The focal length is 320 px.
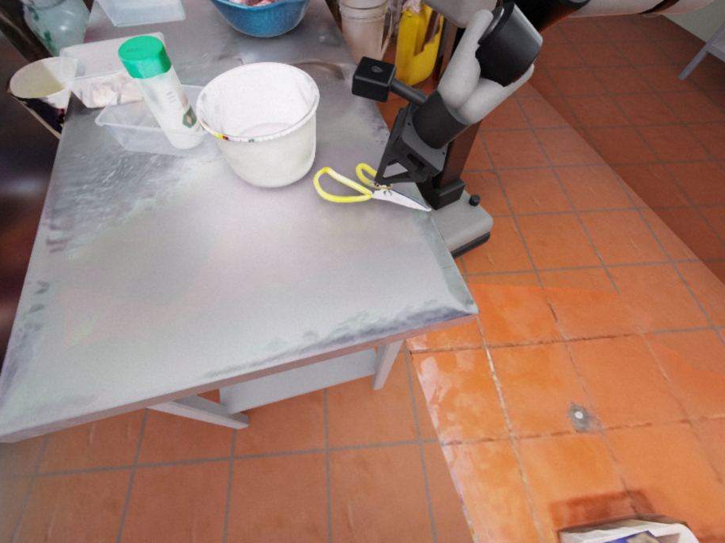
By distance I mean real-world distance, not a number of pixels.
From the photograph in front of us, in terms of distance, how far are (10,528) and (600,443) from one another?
180.1cm

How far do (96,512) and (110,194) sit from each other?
0.988 meters

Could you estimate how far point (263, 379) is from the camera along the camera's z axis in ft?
3.006

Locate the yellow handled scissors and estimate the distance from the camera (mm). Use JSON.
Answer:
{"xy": [405, 201], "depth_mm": 491}

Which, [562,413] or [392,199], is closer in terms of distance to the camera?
[392,199]

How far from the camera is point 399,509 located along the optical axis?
0.933 metres

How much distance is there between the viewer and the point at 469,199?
1.291m

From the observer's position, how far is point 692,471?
1.010 m

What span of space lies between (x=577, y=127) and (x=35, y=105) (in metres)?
2.632

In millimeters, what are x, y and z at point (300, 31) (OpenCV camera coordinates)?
(-154, -589, 803)

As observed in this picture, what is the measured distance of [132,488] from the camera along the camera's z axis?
0.934m

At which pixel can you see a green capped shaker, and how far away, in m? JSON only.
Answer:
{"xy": [164, 92], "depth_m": 0.488}

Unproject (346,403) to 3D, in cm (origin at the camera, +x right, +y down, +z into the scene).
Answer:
(-5.6, 45.2, 107.7)

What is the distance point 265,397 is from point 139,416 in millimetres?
505

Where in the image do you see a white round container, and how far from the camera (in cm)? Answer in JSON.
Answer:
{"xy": [246, 92], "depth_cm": 54.2}

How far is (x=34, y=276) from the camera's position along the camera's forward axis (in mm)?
442

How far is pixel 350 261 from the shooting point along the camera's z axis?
0.470 meters

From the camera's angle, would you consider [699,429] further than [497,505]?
Yes

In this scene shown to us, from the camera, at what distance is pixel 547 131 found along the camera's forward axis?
1836 millimetres

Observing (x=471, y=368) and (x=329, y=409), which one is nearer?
(x=329, y=409)
